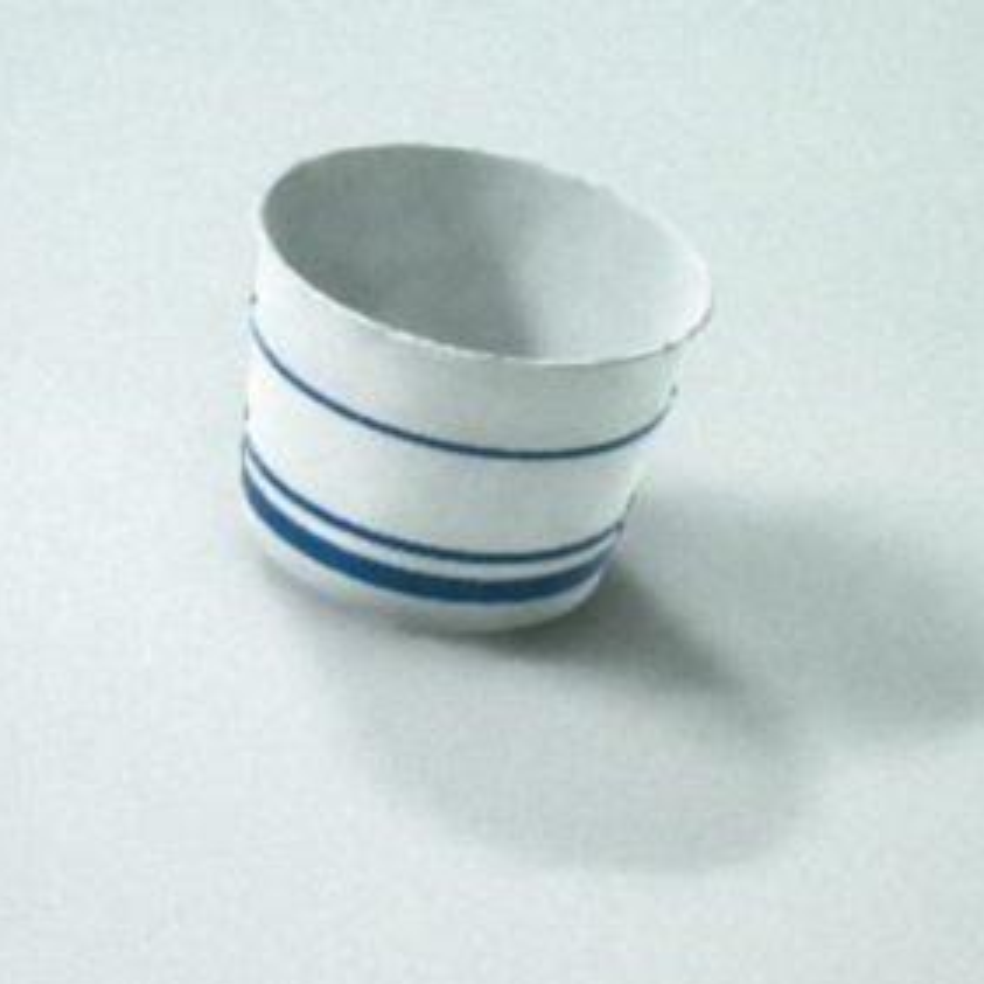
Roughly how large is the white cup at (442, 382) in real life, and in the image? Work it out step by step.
True size: about 6.6 cm
Endpoints: (252, 319), (647, 450)
Size in the image = sqrt((647 - 252)^2 + (450 - 319)^2) = 416 px
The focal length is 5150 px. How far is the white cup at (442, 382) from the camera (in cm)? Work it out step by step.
Depth = focal length * true size / size in the image = 5150 * 6.6 / 416 = 81.7 cm
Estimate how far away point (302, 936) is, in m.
0.744
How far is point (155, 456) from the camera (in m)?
0.856
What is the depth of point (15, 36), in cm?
98.5
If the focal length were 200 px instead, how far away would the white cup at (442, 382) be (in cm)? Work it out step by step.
Depth = focal length * true size / size in the image = 200 * 6.6 / 416 = 3.2 cm
